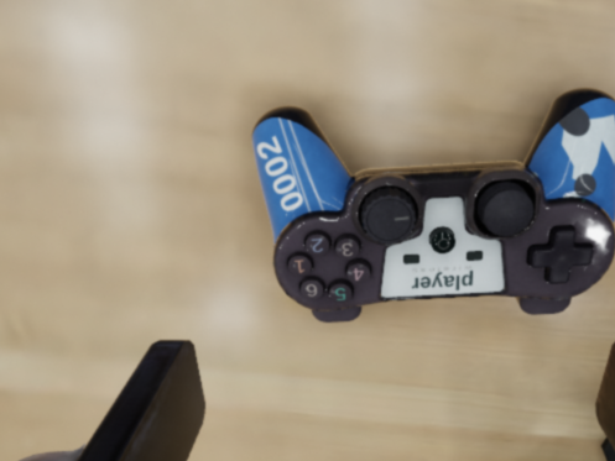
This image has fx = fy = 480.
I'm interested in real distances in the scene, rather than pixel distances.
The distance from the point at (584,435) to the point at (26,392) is 13.0in.
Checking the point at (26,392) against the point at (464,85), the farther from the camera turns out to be the point at (26,392).
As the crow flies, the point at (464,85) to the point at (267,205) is 4.0in.
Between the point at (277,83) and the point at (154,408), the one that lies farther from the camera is the point at (277,83).
